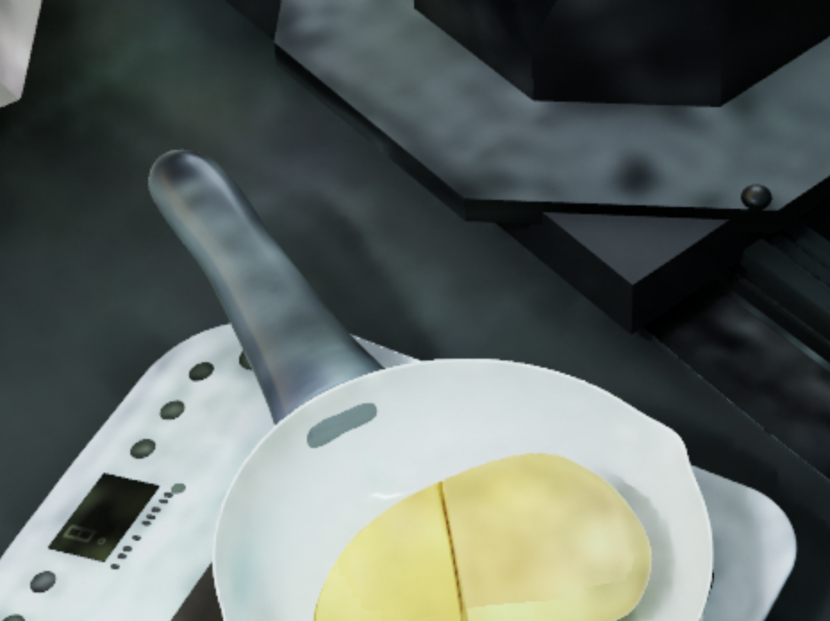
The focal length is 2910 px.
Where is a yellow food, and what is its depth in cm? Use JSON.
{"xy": [473, 545], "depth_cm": 66.6}
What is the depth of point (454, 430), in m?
0.73
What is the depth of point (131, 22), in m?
0.91
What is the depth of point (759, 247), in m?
0.80
